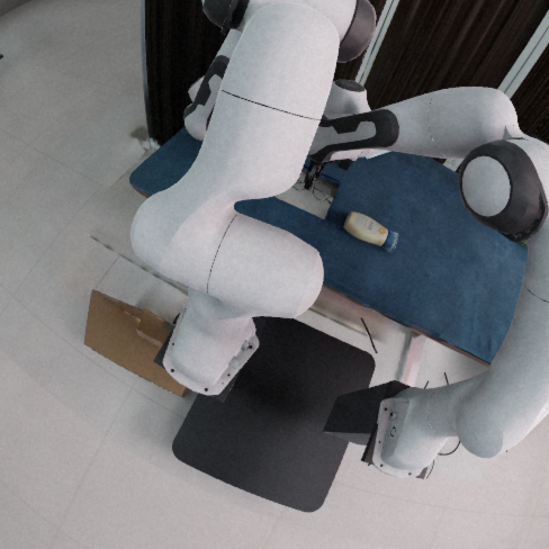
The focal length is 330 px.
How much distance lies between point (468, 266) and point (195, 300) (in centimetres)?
86.0

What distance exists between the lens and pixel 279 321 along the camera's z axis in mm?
1347

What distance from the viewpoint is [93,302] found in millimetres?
1251

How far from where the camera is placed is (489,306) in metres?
0.866

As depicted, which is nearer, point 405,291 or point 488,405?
point 488,405

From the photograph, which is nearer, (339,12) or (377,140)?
(339,12)

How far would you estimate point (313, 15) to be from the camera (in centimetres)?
22.3

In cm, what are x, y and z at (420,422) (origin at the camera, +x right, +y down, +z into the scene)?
(28.6, 30.2, 56.3)

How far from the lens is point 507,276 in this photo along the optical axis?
0.935 m

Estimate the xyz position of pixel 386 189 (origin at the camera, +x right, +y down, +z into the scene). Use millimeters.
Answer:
(365, -274, 993)

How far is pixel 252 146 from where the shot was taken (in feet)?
0.918

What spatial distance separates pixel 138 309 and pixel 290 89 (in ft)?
4.004

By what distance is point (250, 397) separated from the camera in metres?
1.193

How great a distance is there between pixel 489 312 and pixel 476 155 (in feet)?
2.505

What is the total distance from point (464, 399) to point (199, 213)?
519mm

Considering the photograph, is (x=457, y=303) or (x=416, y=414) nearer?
(x=416, y=414)

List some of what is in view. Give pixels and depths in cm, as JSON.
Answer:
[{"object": "yellow sauce bottle", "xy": [358, 222], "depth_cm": 85.2}]

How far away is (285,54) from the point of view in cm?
23.3
